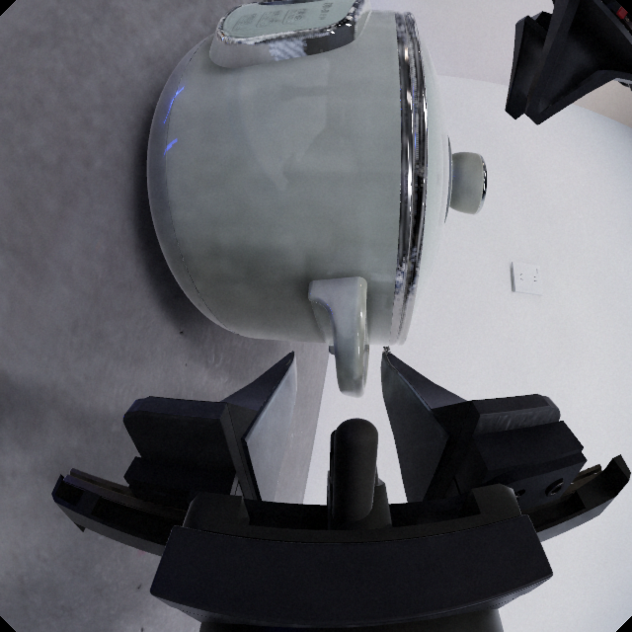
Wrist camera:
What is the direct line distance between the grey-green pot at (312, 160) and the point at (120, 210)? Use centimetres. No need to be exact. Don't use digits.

Ten centimetres

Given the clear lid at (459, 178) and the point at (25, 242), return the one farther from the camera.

The clear lid at (459, 178)

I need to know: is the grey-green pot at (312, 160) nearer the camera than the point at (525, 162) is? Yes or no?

Yes

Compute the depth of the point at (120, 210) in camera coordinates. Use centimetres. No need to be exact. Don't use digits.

Twelve centimetres

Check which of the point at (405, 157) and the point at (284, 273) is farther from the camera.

The point at (284, 273)

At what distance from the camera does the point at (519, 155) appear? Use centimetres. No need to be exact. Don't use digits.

Seventy-eight centimetres

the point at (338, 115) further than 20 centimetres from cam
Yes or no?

No

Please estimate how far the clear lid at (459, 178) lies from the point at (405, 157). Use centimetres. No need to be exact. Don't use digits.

Ten centimetres

